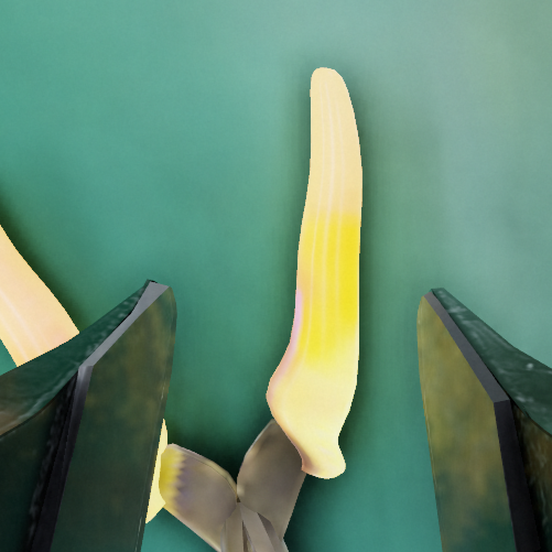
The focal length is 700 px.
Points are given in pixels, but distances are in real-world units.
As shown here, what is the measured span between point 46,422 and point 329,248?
8.4 centimetres

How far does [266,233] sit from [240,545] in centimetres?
7.7

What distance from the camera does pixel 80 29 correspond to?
17.6 centimetres

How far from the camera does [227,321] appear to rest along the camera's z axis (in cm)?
17.8

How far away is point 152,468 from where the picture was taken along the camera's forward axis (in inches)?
5.34

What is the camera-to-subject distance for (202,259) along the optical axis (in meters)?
0.177

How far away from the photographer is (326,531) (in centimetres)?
18.0

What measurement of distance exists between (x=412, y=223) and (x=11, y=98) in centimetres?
10.5

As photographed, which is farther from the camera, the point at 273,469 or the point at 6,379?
the point at 273,469

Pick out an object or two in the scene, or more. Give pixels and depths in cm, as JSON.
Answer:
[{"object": "yellow handled cutting pliers", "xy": [331, 294], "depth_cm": 15.8}]

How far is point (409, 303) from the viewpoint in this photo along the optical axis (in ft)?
0.576

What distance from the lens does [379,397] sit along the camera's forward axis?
177 mm

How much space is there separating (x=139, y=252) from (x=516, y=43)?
0.107m

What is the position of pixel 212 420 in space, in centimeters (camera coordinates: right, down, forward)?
(-1.6, 3.7, 17.9)

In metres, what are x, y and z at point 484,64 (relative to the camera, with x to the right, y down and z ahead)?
(0.051, -0.052, 0.172)

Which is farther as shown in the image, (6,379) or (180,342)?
(180,342)

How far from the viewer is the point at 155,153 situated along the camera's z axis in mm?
177
